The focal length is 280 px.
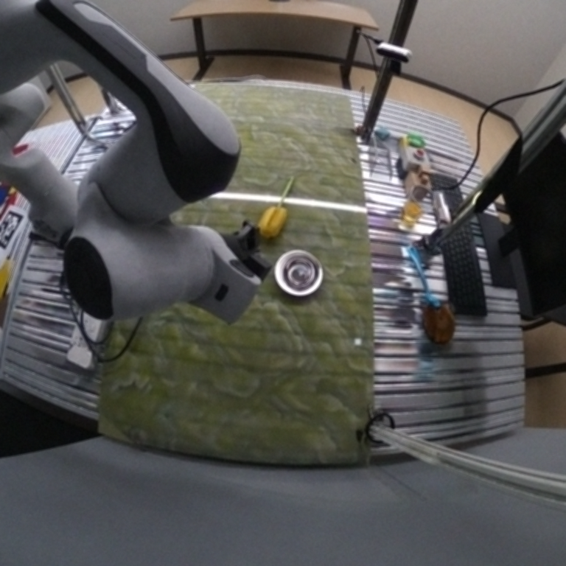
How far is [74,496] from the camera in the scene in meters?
0.20

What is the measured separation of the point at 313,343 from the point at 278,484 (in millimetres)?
291

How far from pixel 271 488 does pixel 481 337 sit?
0.61 meters

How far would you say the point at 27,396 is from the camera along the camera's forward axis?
571 millimetres

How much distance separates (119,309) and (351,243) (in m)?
0.56

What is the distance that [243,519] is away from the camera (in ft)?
0.85

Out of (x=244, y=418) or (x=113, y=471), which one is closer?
(x=113, y=471)

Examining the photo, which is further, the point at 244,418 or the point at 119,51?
the point at 244,418

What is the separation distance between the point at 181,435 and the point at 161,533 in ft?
0.99

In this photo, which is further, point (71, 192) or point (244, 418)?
point (71, 192)

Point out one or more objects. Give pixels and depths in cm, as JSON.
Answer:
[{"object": "brush", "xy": [440, 329], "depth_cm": 54.8}, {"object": "clear acrylic stand", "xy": [376, 155], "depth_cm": 63.9}]

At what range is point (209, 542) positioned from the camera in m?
0.20

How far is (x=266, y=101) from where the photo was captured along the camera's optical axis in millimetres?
830

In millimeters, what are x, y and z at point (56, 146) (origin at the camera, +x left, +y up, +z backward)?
(1067, 643, -879)

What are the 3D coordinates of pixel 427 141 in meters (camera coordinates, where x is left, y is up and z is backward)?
(-0.528, 0.517, -0.821)

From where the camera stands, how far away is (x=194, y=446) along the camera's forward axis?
473 millimetres

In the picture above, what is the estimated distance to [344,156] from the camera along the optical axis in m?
0.75

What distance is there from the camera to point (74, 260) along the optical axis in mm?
174
